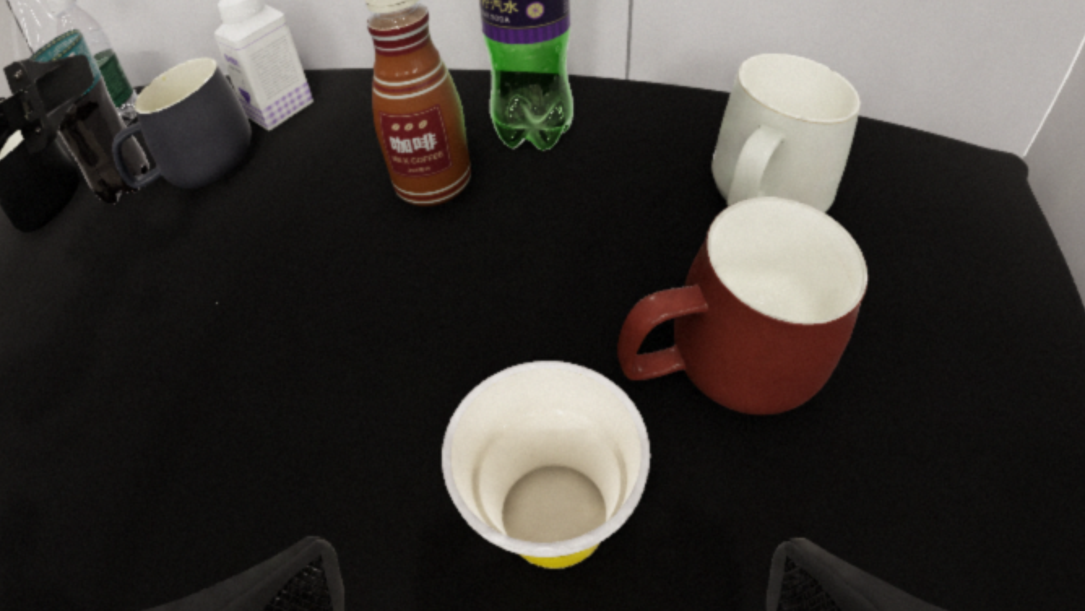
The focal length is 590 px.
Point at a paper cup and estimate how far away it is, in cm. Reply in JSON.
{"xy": [536, 444], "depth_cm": 26.4}
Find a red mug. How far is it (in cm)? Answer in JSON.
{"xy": [780, 340], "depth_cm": 24.5}
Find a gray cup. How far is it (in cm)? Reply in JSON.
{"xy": [195, 125], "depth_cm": 37.9}
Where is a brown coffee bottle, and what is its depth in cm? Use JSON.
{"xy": [402, 99], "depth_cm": 32.6}
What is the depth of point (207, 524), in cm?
26.9
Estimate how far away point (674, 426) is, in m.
0.31
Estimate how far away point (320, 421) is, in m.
0.31
